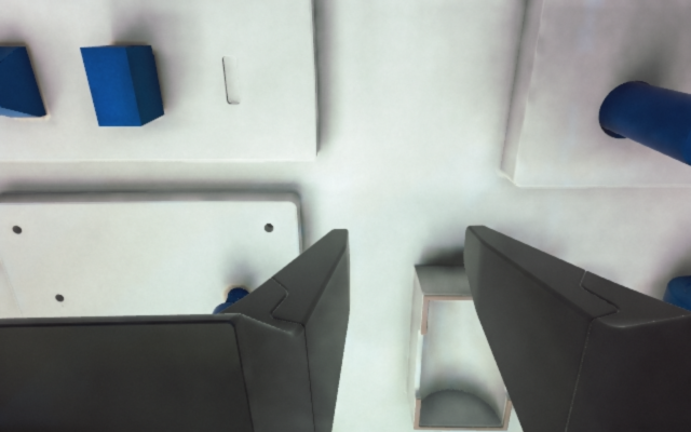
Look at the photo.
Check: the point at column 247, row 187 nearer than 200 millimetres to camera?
Yes.
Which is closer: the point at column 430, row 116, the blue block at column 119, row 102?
The blue block at column 119, row 102.
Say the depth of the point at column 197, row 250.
~158 millimetres.
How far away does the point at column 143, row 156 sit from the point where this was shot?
~145 millimetres.
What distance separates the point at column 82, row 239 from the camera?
~157 millimetres.
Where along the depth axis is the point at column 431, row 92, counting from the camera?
~144 millimetres.
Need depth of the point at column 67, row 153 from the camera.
~144 millimetres.
